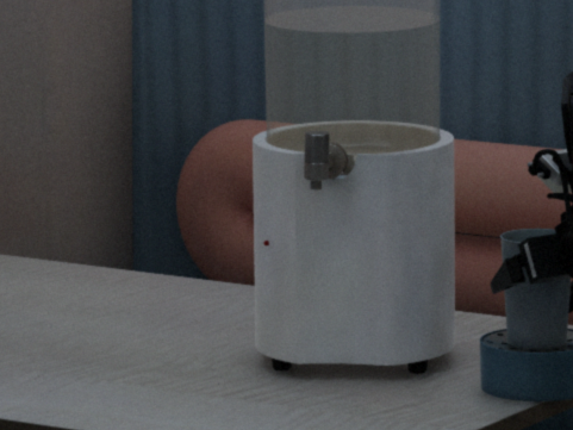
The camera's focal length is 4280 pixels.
**does the spot at (304,378) sit further than 3.5 meters away from the lens**
Yes.

**For this image, is the drink dispenser at (353,226) less than 2 meters away from the camera?**
No.

**How far into the scene is the blue grey round drip tray at (499,368), counting from the camera?**
4.28 meters from the camera.

**Give the depth of the spot at (279,192) relative to the camera.**
That's 4.36 meters.

**Does the camera see the spot at (130,117) from a shorter distance than the spot at (241,286)?**
No.

**Roughly how far is the spot at (130,117) from the blue grey round drip tray at (499,368) in the actual scene?**
They're about 1.47 meters apart.

